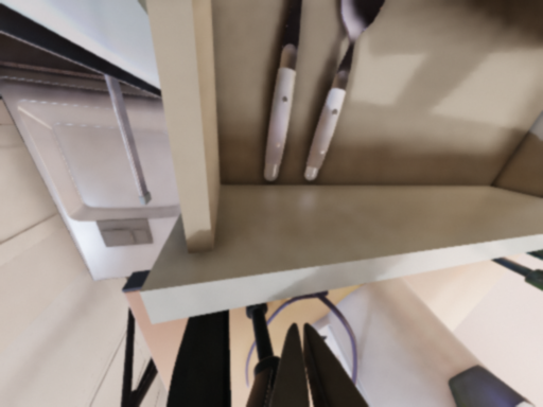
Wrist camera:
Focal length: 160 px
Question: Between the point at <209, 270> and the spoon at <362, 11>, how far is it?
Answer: 0.203 m

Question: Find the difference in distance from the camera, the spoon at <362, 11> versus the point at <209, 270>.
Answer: 0.058 m

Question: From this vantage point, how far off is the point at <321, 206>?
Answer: 0.128 m

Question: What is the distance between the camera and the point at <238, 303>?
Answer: 0.067 m

